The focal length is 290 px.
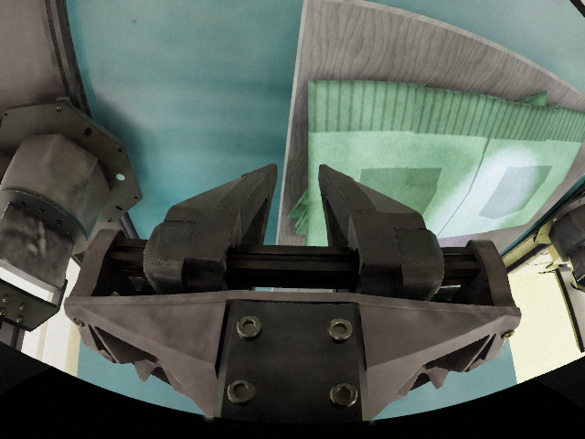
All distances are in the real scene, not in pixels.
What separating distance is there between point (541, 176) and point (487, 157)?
0.088m

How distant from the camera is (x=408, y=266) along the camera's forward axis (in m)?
0.074

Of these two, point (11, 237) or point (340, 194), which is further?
point (11, 237)

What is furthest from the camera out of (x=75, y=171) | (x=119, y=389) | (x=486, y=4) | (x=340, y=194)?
(x=119, y=389)

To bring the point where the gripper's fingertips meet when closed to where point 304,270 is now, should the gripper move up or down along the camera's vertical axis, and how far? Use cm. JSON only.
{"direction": "down", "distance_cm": 4.2}

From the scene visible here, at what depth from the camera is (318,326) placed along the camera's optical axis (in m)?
0.055

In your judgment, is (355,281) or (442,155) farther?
(442,155)

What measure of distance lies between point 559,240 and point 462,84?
564mm

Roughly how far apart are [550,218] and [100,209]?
774mm

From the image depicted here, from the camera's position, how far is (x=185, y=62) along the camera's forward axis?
22.2 cm

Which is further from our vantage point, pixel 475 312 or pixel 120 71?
pixel 120 71

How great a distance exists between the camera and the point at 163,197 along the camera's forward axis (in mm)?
378

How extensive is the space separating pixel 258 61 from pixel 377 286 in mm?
229

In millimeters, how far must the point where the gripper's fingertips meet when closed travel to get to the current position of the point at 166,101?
184

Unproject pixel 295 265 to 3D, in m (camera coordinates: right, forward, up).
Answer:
(0.001, 0.086, -0.014)

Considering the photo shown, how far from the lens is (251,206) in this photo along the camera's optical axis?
106 millimetres

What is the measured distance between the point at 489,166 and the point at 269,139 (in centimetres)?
22.4

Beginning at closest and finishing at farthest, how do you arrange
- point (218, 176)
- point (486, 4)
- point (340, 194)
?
point (340, 194) < point (486, 4) < point (218, 176)

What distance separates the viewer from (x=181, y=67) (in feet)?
0.738

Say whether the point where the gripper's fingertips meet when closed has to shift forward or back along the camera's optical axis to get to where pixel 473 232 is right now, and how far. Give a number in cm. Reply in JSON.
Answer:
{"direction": "forward", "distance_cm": 11.3}

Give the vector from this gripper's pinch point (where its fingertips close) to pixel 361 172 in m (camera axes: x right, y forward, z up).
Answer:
(0.044, 0.028, 0.005)

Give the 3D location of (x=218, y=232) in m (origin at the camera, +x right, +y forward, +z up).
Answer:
(-0.022, 0.082, -0.004)

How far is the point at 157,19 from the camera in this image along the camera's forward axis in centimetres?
18.2

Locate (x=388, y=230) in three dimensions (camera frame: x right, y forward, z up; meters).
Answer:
(0.029, 0.083, -0.003)

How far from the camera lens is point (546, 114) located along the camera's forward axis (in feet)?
0.492

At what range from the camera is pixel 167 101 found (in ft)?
0.835

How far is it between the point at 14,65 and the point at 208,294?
0.353 m
